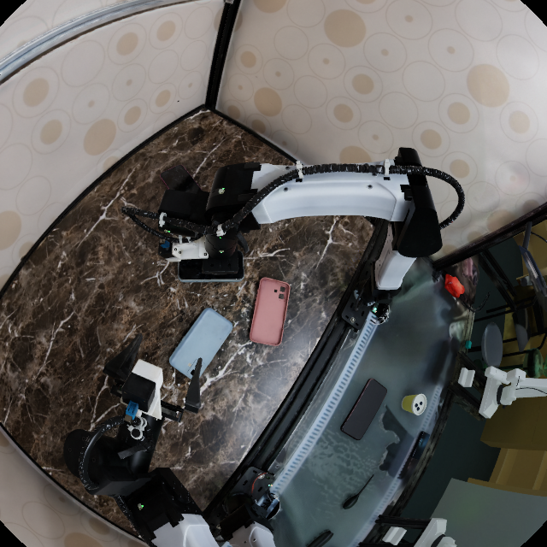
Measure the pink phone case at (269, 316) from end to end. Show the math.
Actual size ≈ 15.2 cm
Endpoints: (264, 344), (276, 280)
Size in pixels = √((276 - 264)² + (344 - 280)²) = 65 px
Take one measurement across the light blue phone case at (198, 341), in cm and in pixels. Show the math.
Actual size ≈ 7.3 cm
Endpoints: (186, 333), (215, 353)
Size in pixels = √((215 - 186)² + (353 - 333)²) = 35 px
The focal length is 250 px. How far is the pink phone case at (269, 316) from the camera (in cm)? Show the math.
Distance from the camera = focal length · actual size / size in pixels = 250 · 15.2 / 65 = 58.5 cm
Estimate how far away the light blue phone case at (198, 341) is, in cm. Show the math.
Distance from the camera = focal length · actual size / size in pixels = 250 · 7.3 / 35 = 52.1 cm
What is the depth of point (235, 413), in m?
0.48
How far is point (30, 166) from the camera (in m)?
0.33
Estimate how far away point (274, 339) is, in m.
0.56
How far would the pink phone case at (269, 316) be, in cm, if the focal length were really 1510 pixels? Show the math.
Distance from the camera = focal length · actual size / size in pixels = 1510 · 15.2 / 65 = 353.1 cm
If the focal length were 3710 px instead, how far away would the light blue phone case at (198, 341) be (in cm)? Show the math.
Distance from the camera = focal length · actual size / size in pixels = 3710 · 7.3 / 35 = 773.8 cm
